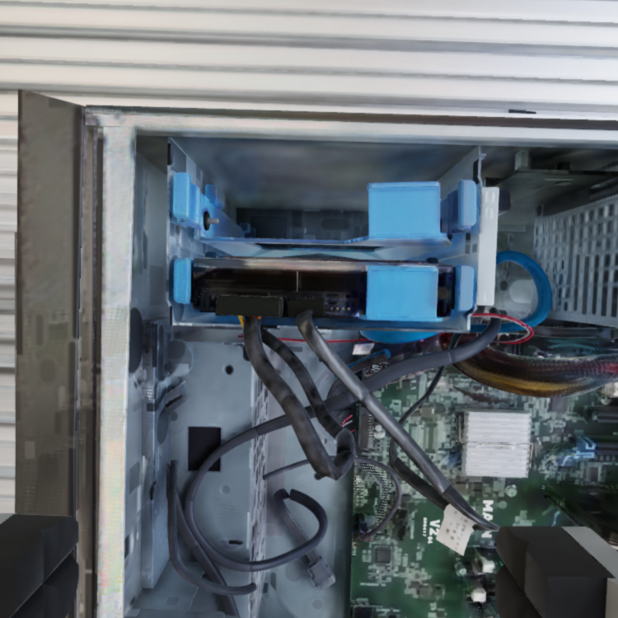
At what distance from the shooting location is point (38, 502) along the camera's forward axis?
0.160m

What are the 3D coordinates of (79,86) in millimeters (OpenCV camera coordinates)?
(-167, -162, 334)

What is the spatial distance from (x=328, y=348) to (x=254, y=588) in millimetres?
131

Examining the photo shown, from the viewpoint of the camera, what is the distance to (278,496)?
0.307 m

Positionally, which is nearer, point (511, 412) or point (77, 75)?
point (511, 412)

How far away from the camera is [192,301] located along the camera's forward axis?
0.602ft

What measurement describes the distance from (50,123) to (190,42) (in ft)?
0.758

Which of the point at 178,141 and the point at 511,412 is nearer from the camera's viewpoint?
the point at 178,141

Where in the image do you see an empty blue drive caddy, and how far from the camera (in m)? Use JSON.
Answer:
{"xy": [428, 223], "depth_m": 0.169}

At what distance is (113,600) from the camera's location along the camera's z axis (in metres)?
0.161

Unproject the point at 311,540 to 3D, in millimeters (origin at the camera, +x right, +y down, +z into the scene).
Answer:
(1, 128, 253)

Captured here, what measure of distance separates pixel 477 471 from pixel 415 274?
0.624 ft

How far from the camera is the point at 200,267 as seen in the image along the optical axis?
0.178m

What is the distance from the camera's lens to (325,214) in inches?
12.55

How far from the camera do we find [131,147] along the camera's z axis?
0.155 metres

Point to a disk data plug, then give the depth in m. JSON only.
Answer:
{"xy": [293, 307], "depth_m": 0.165}

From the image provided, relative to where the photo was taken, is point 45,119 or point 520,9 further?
point 520,9

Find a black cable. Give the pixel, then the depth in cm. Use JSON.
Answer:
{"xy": [456, 506], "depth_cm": 15.6}

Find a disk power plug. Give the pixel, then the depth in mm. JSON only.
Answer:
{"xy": [231, 302], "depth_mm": 163}

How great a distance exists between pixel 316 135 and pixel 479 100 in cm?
23.1

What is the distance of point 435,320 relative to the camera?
0.171 m
